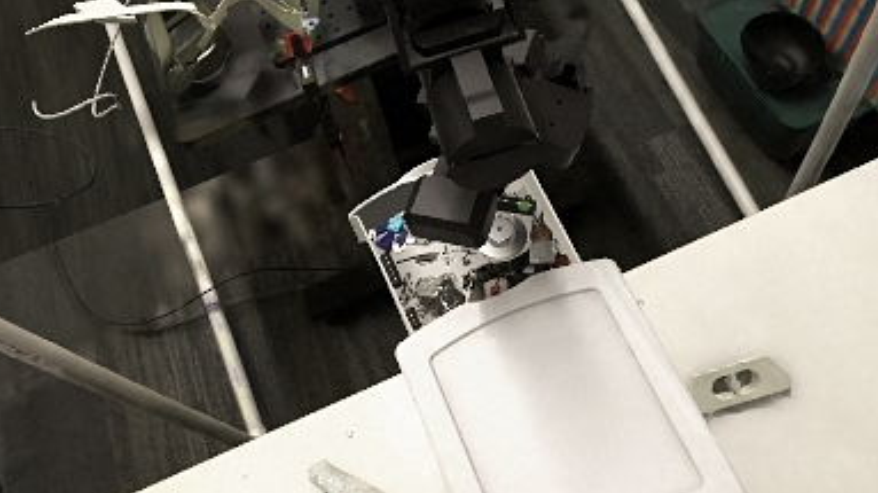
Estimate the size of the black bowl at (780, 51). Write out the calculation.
Real size ≈ 15.5 cm
Edges: (745, 58), (825, 38)
Size in the image = √((825 - 745)² + (58 - 38)²) = 82 px
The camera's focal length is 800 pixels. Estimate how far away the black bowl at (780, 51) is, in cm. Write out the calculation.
Distance = focal length · real size / size in the image = 800 · 15.5 / 82 = 151.2 cm
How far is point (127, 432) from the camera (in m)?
1.642
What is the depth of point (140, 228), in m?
1.861
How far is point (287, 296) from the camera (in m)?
1.718
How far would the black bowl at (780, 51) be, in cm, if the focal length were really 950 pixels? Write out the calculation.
Distance = focal length · real size / size in the image = 950 · 15.5 / 82 = 179.6 cm
